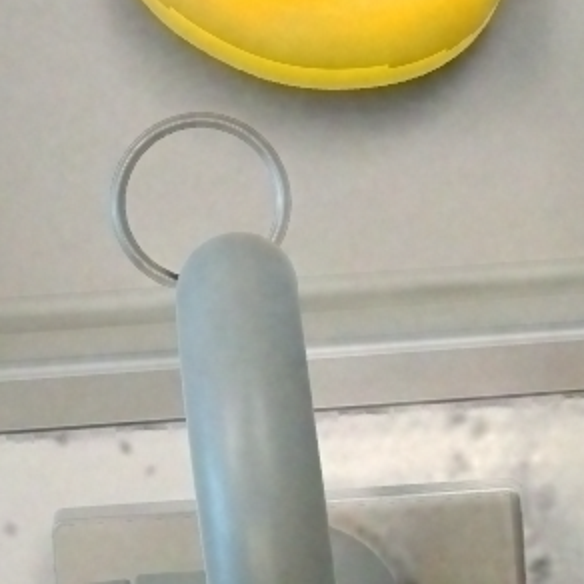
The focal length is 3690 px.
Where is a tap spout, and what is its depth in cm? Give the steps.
Position in the image: (235, 275)
Edge pixels: (186, 420), (313, 404)
Apparent size = √((313 - 186)² + (420 - 404)²) = 128 px
True size ≈ 1.9 cm
Distance from the camera = focal length × true size / apparent size = 3690 × 1.9 / 128 = 54.8 cm
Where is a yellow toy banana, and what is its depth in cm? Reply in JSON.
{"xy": [265, 5], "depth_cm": 77.9}
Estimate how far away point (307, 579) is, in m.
0.544
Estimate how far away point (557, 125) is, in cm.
80.8
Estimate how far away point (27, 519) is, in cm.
73.2
